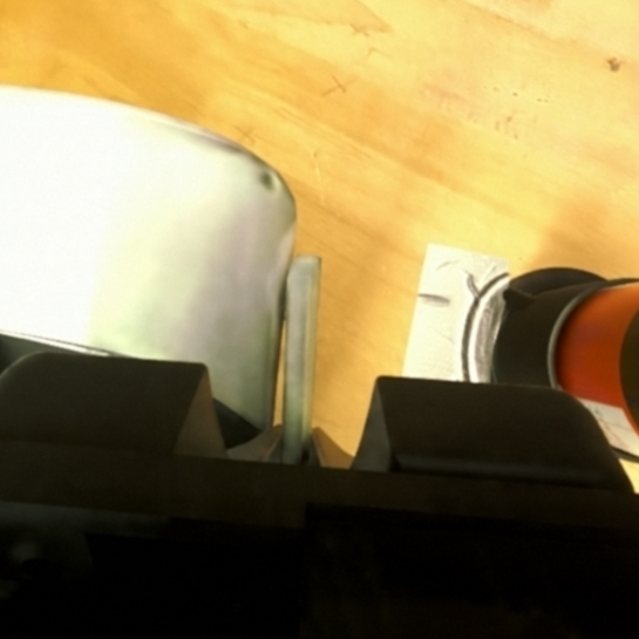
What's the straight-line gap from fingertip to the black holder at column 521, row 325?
154 mm.
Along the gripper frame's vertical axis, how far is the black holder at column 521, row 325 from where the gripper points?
Down: 34 mm.
